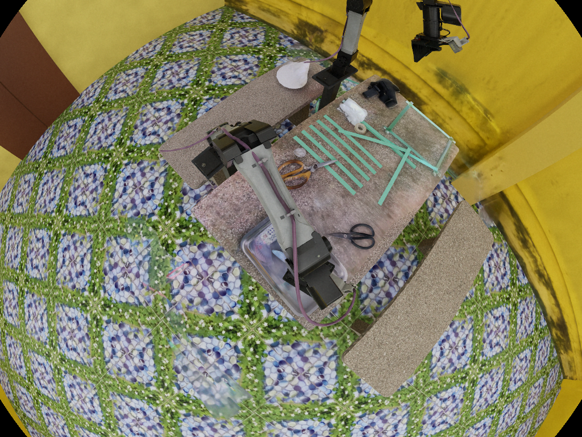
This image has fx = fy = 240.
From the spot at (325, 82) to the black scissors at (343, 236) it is 0.647m.
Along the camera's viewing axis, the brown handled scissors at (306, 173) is 0.757m out.
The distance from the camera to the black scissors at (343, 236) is 0.719m.
